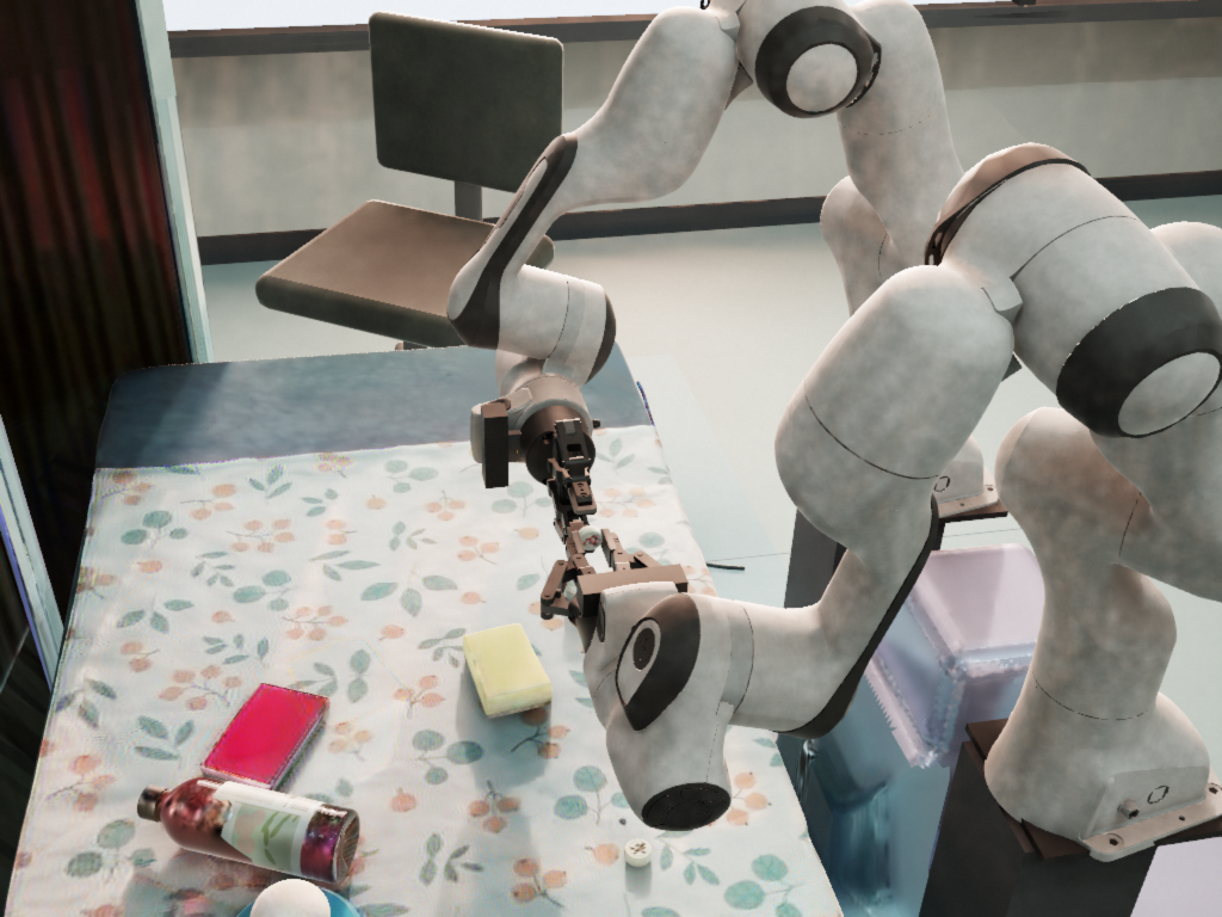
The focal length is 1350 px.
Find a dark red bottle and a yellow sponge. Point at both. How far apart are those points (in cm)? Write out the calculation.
Dark red bottle: pixel (191, 806), depth ≈ 117.1 cm
Yellow sponge: pixel (514, 677), depth ≈ 135.8 cm
Difference in the image plane ≈ 27.9 cm
Depth difference = 135.8 - 117.1 = 18.7 cm
Total distance = sqrt(difference in the image plane^2 + depth difference^2) = sqrt(27.9^2 + 18.7^2) = 33.6 cm
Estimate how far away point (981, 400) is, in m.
0.834
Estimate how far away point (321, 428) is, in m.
1.780
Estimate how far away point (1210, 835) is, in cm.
125.4
